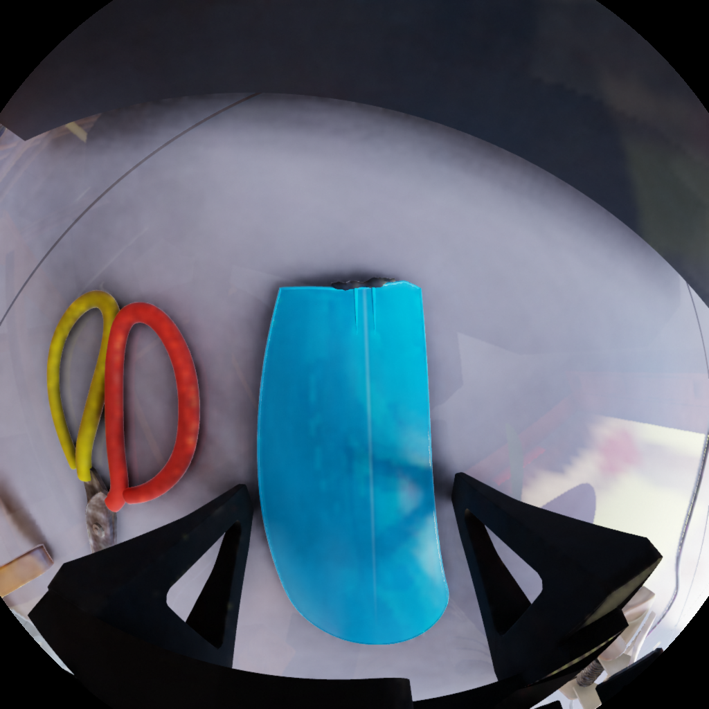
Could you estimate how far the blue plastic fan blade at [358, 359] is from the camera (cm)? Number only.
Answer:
9.4
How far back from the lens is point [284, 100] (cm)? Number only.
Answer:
10.9
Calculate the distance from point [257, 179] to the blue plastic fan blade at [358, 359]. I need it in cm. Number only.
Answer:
8.9
